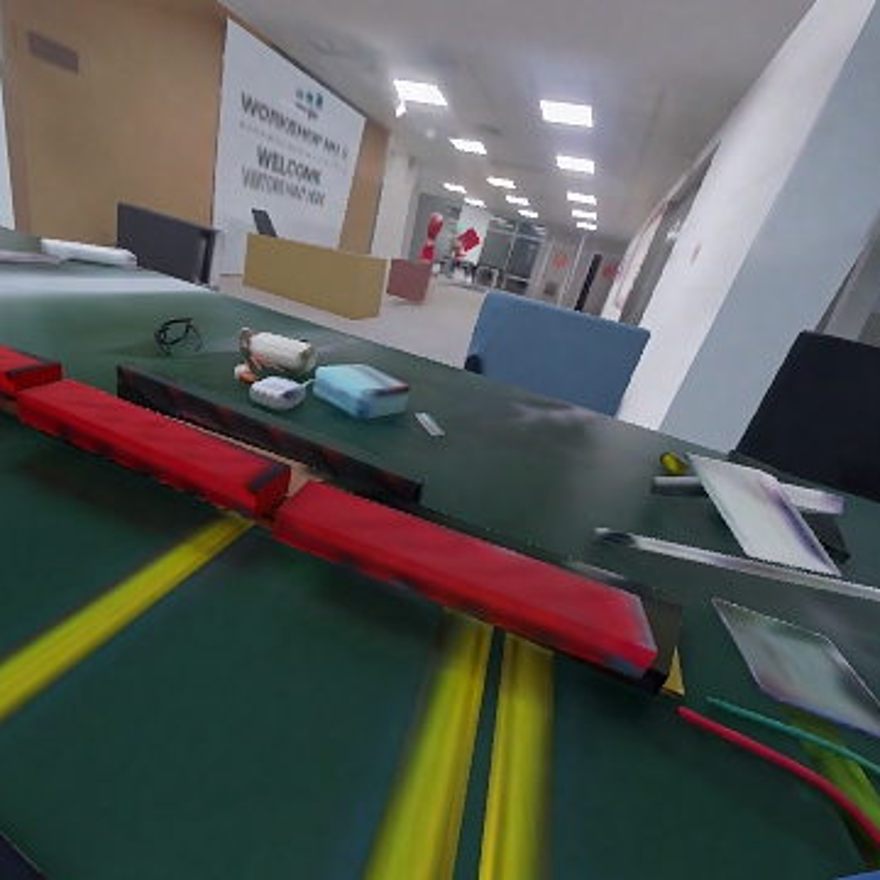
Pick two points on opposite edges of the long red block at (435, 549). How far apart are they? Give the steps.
Real size ~ 24.5 cm
Opposite edges: (296, 492), (676, 650)
Size in the image = sqrt((676 - 296)**2 + (650 - 492)**2) = 412 px
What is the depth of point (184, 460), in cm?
29.4
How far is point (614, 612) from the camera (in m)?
0.25
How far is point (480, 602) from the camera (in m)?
0.25
